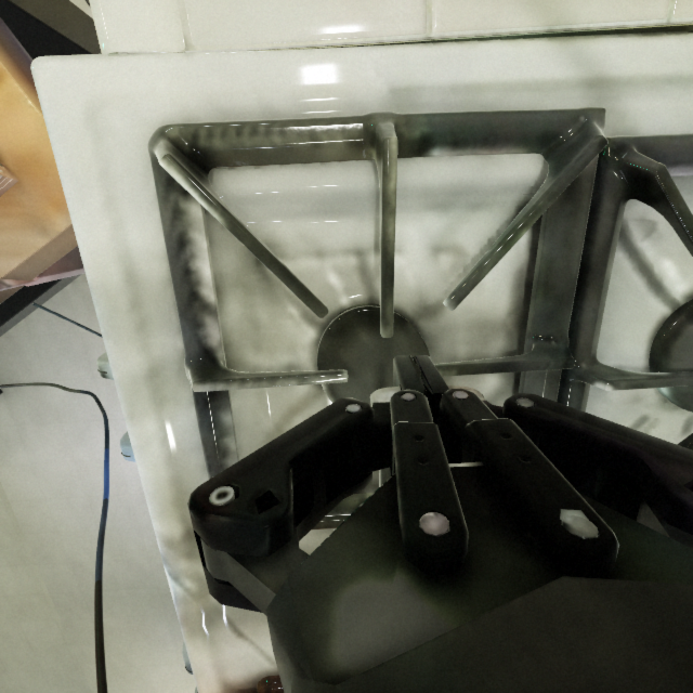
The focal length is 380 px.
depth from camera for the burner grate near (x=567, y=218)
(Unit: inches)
8.3 in from the camera.
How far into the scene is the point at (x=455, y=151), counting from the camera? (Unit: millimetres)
Maybe 200 mm.
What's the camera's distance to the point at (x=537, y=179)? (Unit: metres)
It's roughly 0.211 m from the lens.
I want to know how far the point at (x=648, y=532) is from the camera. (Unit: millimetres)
The depth is 75 mm.
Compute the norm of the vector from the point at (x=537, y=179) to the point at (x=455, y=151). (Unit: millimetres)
Just about 50 mm.
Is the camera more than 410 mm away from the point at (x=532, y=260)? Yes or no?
no
